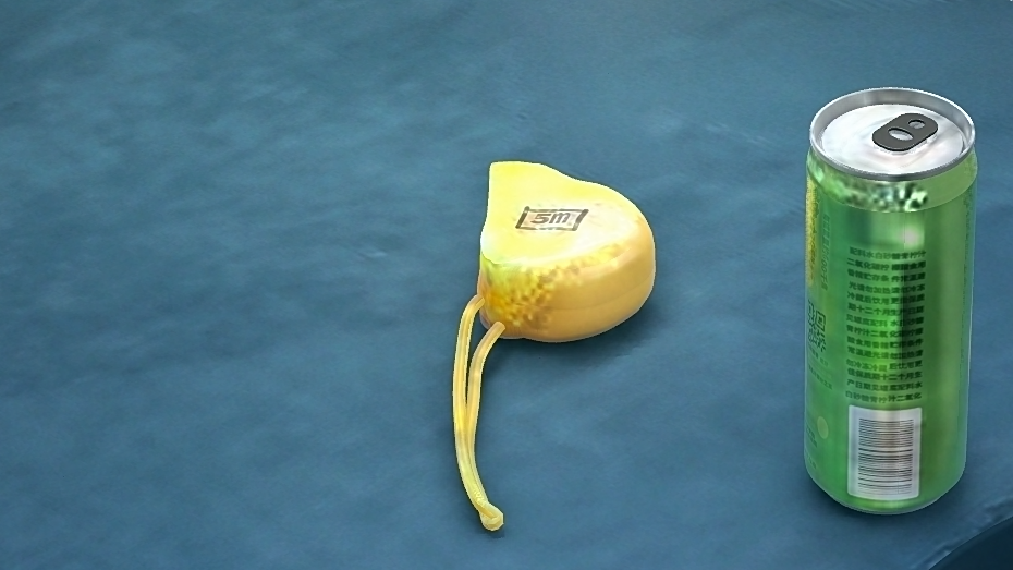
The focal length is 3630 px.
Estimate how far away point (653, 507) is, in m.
1.310
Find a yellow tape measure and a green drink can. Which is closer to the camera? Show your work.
Yellow tape measure: at (561, 251), depth ~ 137.8 cm
Green drink can: at (903, 233), depth ~ 122.5 cm
Depths: 122.5 < 137.8
Answer: green drink can
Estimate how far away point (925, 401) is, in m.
1.268
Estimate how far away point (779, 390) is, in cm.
136.5
